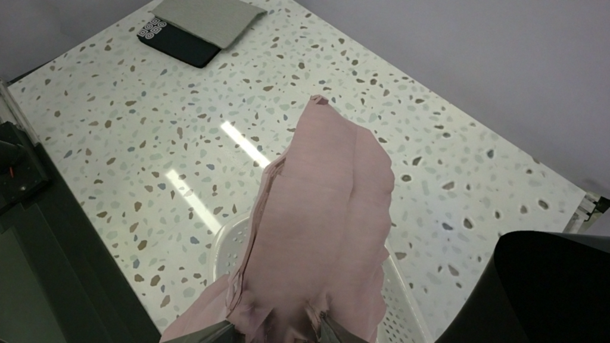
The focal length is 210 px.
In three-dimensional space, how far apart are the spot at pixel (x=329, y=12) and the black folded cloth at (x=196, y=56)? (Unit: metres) Around 0.359 metres.
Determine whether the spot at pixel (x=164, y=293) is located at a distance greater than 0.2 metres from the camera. Yep.
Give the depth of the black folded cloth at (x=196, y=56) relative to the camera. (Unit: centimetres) Around 52.0 centimetres.
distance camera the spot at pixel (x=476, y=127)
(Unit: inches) Around 17.7 inches.
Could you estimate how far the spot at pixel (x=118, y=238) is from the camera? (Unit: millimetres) Around 399 millimetres.
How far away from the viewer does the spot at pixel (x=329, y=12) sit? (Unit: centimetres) Around 55.5 centimetres.
